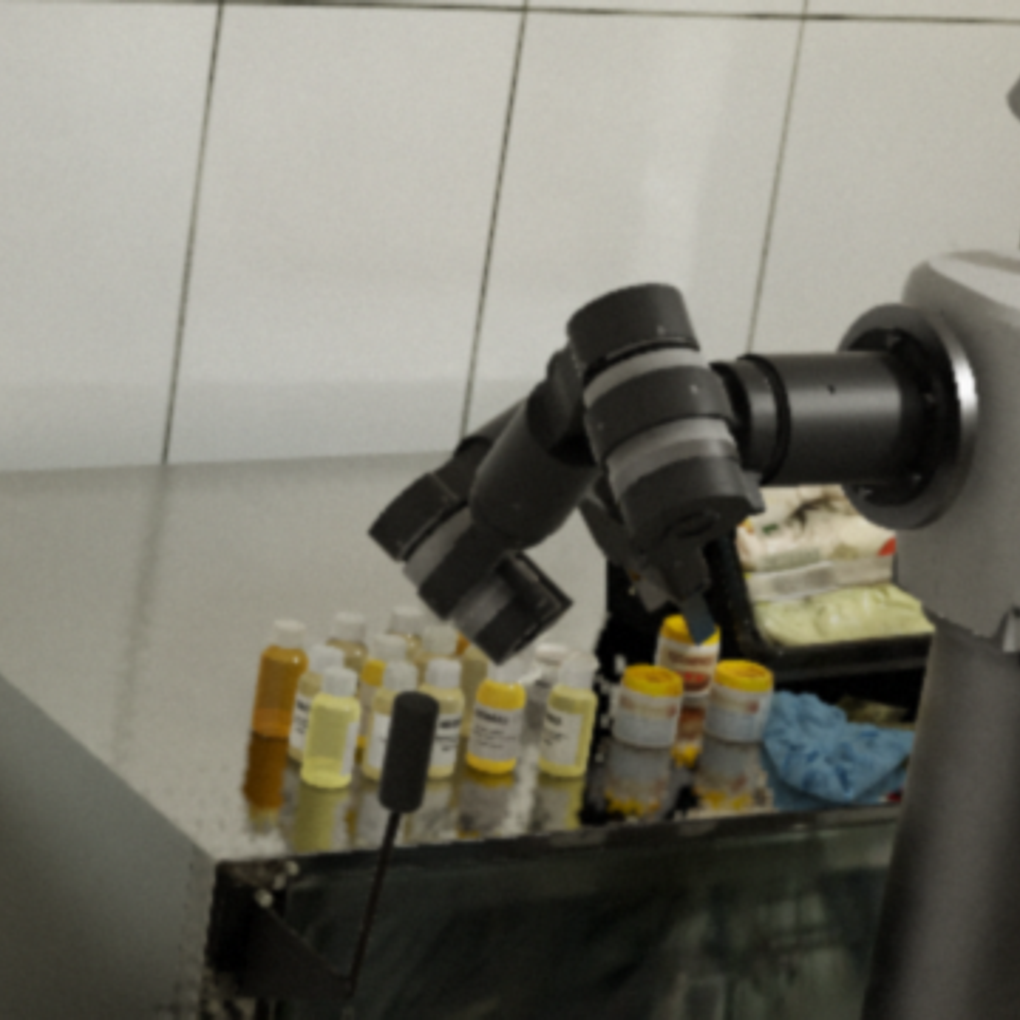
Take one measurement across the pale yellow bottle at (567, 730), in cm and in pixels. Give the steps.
Physical span ~ 7.9 cm
Edges: (560, 775), (574, 688)
Span in the image = sqrt((574 - 560)**2 + (775 - 688)**2) = 88 px
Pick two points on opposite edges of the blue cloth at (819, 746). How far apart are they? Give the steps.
Physical span ~ 12.3 cm
Edges: (765, 726), (889, 772)
Span in the image = sqrt((889 - 765)**2 + (772 - 726)**2) = 132 px
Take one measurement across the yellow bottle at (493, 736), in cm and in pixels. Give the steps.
Physical span ~ 7.8 cm
Edges: (488, 770), (503, 682)
Span in the image = sqrt((503 - 488)**2 + (770 - 682)**2) = 89 px
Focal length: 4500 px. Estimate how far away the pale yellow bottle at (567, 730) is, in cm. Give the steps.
Depth = focal length * physical span / span in the image = 4500 * 7.9 / 88 = 404.0 cm
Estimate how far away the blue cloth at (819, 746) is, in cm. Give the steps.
Depth = focal length * physical span / span in the image = 4500 * 12.3 / 132 = 419.3 cm
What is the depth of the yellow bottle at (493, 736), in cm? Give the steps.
Depth = focal length * physical span / span in the image = 4500 * 7.8 / 89 = 394.4 cm
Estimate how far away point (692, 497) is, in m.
3.29
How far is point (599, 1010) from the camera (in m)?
3.88
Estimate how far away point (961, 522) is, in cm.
350.0
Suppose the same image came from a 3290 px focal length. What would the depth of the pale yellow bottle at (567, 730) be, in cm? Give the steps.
Depth = focal length * physical span / span in the image = 3290 * 7.9 / 88 = 295.4 cm
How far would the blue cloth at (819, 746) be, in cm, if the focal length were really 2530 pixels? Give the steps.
Depth = focal length * physical span / span in the image = 2530 * 12.3 / 132 = 235.8 cm
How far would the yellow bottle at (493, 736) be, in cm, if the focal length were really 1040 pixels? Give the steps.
Depth = focal length * physical span / span in the image = 1040 * 7.8 / 89 = 91.1 cm
